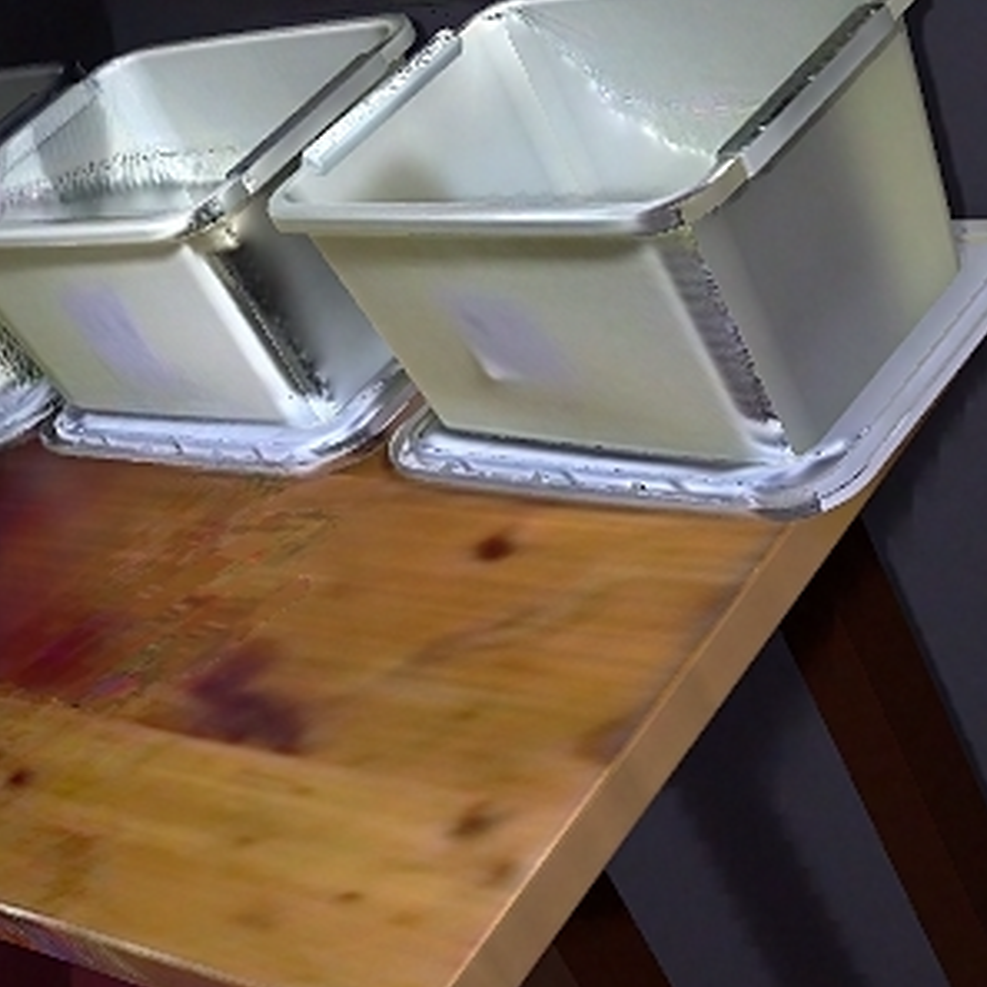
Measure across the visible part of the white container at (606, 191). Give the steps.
True size ≈ 24.2 cm
Edges: (326, 261), (946, 198)
Size in the image = sqrt((946 - 326)^2 + (261 - 198)^2) = 623 px
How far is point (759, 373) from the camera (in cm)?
77.6
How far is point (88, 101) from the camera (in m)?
1.120
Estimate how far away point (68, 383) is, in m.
1.085
